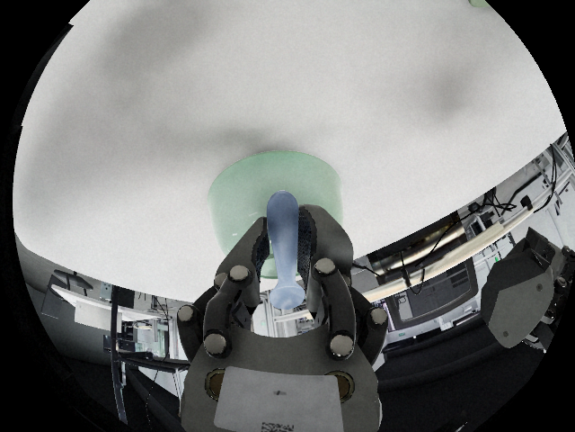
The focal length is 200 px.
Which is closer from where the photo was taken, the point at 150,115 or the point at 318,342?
the point at 318,342

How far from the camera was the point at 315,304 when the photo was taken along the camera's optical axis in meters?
0.097

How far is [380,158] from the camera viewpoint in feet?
0.600

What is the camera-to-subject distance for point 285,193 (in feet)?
0.376

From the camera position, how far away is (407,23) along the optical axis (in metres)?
0.073

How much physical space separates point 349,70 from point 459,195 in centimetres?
32.0

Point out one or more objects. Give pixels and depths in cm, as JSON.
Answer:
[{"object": "blue spoon", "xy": [284, 214], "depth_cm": 11.9}]

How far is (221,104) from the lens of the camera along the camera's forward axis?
4.69 inches

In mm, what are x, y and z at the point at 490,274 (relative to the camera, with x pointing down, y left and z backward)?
(37, -129, -77)

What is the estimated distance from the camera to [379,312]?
7.5 centimetres

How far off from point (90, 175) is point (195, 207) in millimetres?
128

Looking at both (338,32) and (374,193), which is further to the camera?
(374,193)

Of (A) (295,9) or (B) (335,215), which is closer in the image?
(A) (295,9)

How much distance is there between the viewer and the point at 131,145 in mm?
125

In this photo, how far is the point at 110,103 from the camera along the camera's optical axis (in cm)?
9.0

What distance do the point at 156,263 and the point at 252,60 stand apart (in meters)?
0.363

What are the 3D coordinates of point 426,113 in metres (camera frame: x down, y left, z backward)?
(-0.094, -0.127, -0.137)

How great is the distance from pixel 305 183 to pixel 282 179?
0.061 feet
